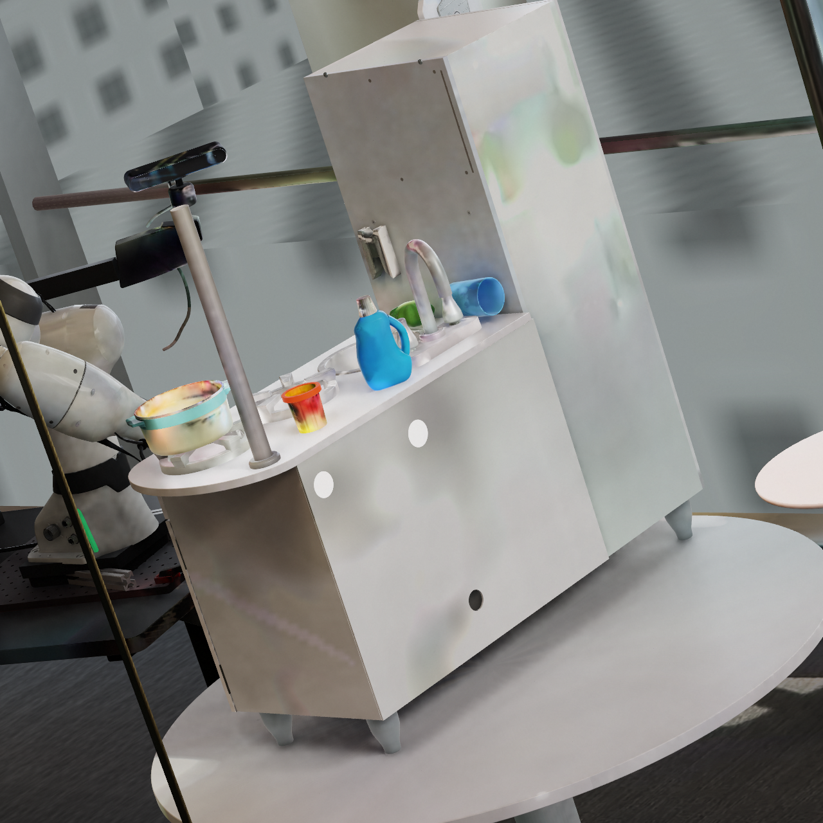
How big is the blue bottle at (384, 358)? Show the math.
Actual span ≈ 10.6 cm
Opposite edges: (378, 309), (388, 387)
Span in the image = √((388 - 378)² + (387 - 309)²) = 79 px
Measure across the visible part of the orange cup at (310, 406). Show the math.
Actual span ≈ 4.3 cm
Opposite edges: (291, 413), (322, 402)
Span in the image = √((322 - 291)² + (413 - 402)²) = 33 px
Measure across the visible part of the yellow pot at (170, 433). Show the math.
Actual span ≈ 11.9 cm
Opposite edges: (142, 432), (228, 404)
Span in the image = √((228 - 142)² + (432 - 404)²) = 90 px
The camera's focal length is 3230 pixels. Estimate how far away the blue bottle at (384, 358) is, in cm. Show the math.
Distance = focal length · actual span / span in the image = 3230 · 10.6 / 79 = 433.4 cm
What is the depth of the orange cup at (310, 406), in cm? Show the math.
Distance = focal length · actual span / span in the image = 3230 · 4.3 / 33 = 420.9 cm
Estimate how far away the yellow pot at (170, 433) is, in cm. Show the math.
Distance = focal length · actual span / span in the image = 3230 · 11.9 / 90 = 427.1 cm
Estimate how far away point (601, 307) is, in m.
4.630
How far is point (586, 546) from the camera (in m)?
4.578
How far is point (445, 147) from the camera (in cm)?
448.0
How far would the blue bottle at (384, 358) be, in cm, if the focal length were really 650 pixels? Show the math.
Distance = focal length · actual span / span in the image = 650 · 10.6 / 79 = 87.2 cm
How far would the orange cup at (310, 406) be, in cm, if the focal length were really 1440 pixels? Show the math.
Distance = focal length · actual span / span in the image = 1440 · 4.3 / 33 = 187.6 cm
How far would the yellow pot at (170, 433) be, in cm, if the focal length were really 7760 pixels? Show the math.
Distance = focal length · actual span / span in the image = 7760 · 11.9 / 90 = 1026.0 cm
